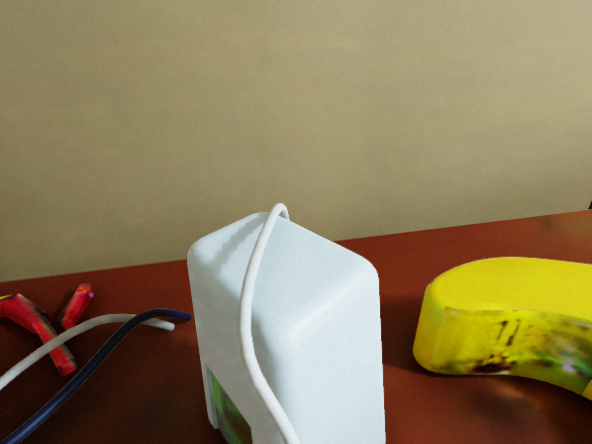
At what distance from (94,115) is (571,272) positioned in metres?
0.255

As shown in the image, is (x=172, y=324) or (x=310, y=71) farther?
(x=310, y=71)

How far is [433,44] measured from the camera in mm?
253

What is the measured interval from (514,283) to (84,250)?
25.8 cm

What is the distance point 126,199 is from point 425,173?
202 mm

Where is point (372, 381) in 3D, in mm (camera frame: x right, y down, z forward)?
(26, 54, 147)

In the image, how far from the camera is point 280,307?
0.114m

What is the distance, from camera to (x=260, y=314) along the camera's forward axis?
0.112 meters

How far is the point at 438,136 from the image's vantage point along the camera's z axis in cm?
28.8

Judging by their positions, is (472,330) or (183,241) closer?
(472,330)

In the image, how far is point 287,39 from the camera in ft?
0.777

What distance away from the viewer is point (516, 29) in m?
0.257

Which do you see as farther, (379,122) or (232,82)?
(379,122)

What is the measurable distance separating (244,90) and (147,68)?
0.053 metres

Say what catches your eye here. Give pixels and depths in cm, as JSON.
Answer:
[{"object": "dark blue cable", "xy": [34, 420], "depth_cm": 15.2}]

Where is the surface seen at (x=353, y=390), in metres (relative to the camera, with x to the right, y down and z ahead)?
(0.019, 0.055, 0.139)

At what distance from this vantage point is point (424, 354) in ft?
0.651

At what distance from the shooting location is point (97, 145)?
0.824 feet
